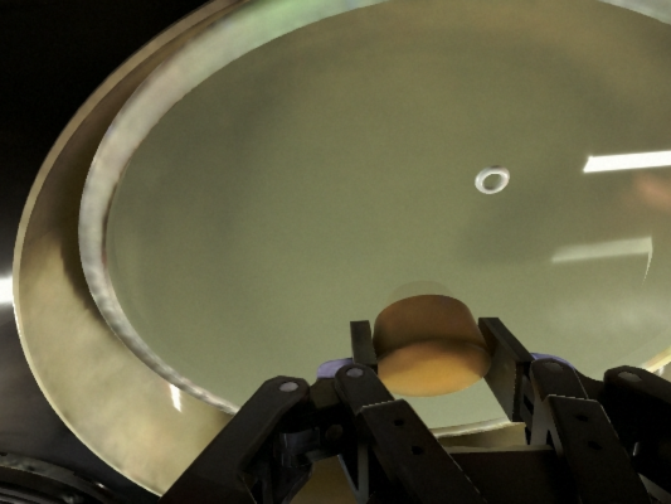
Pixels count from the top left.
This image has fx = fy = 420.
Query: Please determine whether pixel (124, 374) is closer to the camera than pixel (122, 15). (yes/no)
Result: No
Query: What distance separates pixel (368, 332) from the camera (millimetres)? Leave out the unit.
Result: 151
Query: How far does the camera sit from pixel (219, 10) (millimetres)? Leave out the unit.
Result: 89
Query: Which is nearer to us in this shot, pixel (223, 484) or pixel (311, 452)?
Result: pixel (223, 484)
Query: Compute the depth of pixel (666, 397) in camera coordinates. (in millimetres) Leave out the unit.
Result: 102
Query: In the actual world, pixel (223, 484) is how far from pixel (666, 397) (millimetres)? Leave out the unit.
Result: 107
